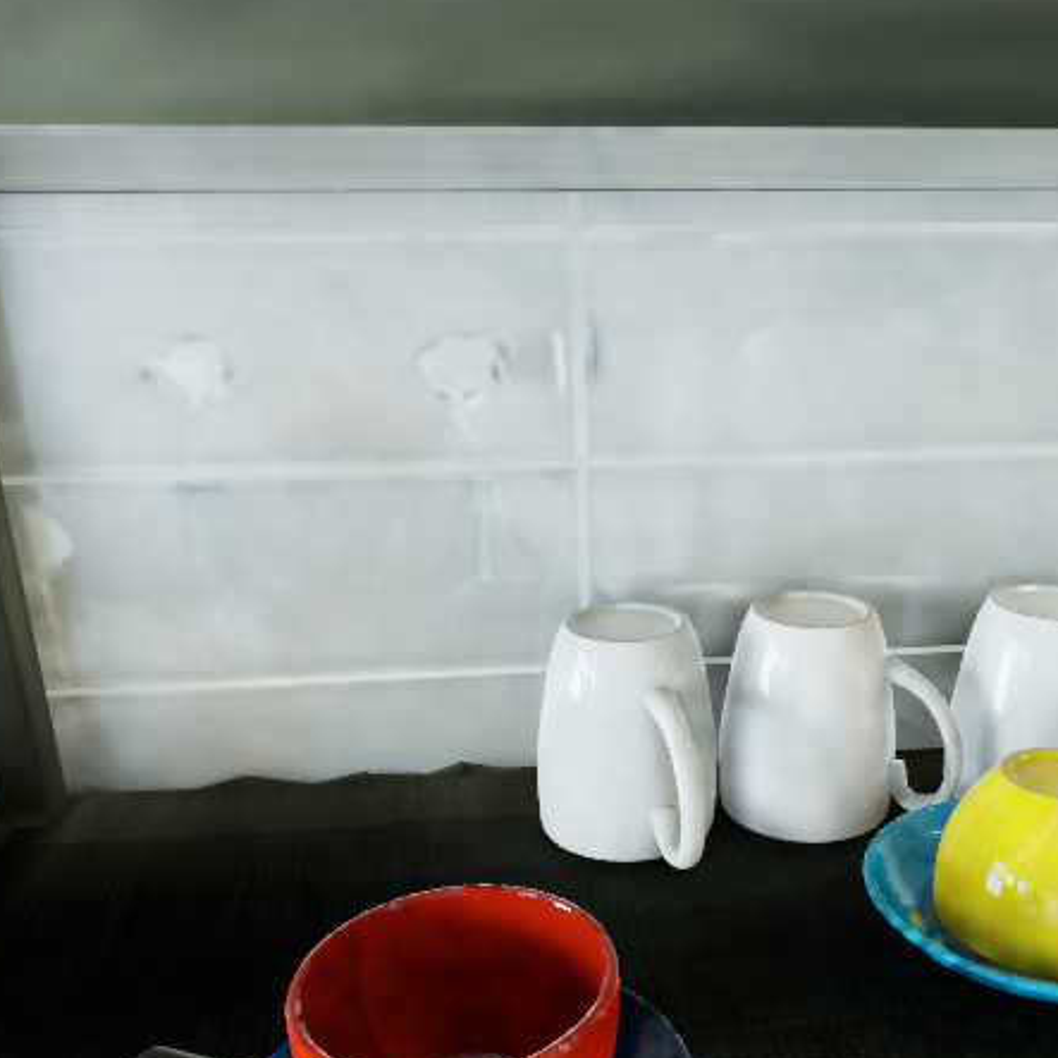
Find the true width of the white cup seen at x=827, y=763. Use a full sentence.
Side to side, the width of the white cup seen at x=827, y=763 is about 10.6 cm.
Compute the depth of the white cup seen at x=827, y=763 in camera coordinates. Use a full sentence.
The camera is separated from the white cup seen at x=827, y=763 by 49.0 cm.
